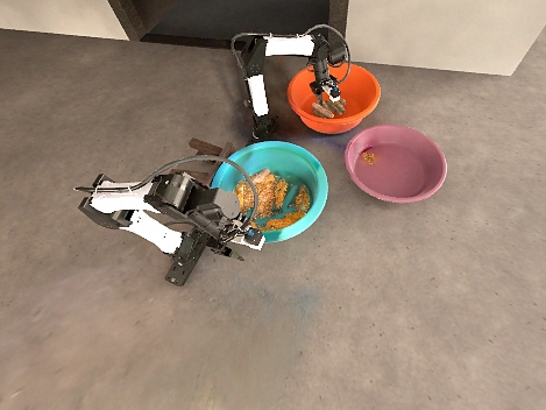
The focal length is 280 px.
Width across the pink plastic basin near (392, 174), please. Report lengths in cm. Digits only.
36.7
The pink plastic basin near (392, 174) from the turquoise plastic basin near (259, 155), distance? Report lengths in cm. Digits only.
54.5
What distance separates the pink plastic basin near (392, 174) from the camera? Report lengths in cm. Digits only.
113.7
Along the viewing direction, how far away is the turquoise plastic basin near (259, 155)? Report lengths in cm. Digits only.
113.5
